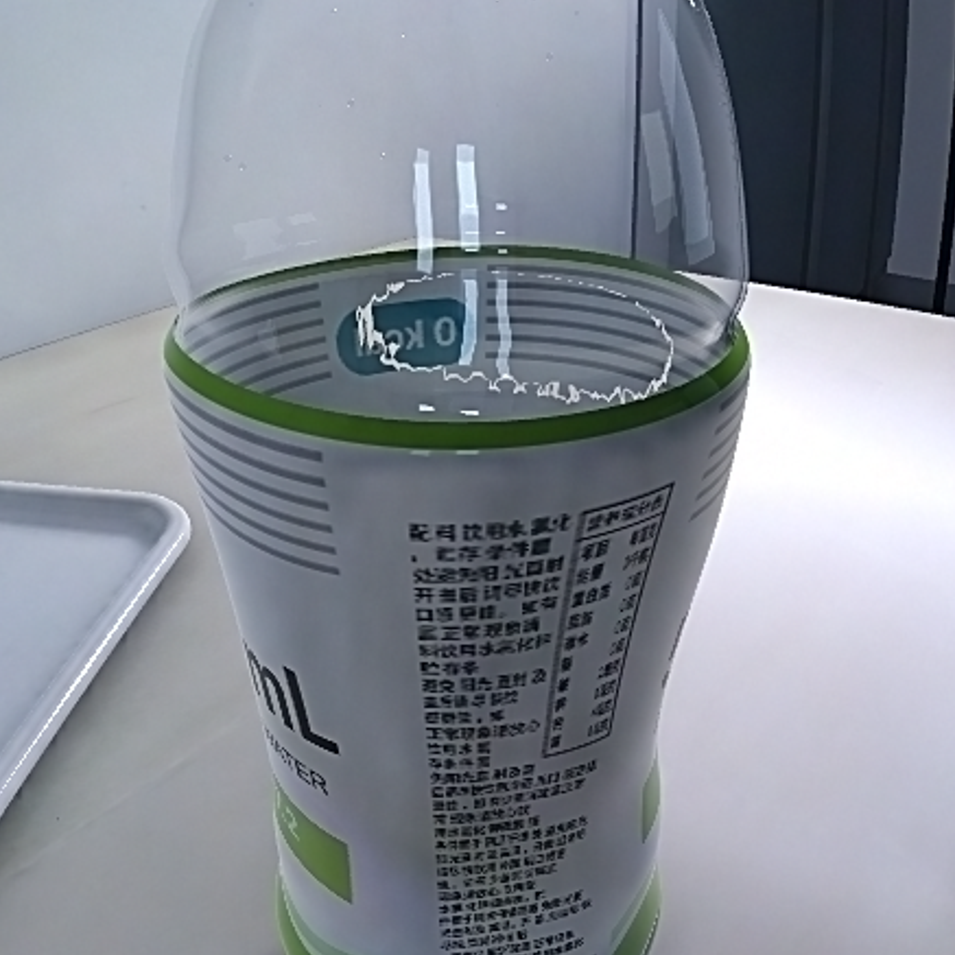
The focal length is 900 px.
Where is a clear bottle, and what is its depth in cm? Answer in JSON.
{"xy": [516, 108], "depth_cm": 6.9}
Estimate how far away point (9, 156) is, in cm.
51.2
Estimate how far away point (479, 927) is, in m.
0.108
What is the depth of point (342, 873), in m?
0.110
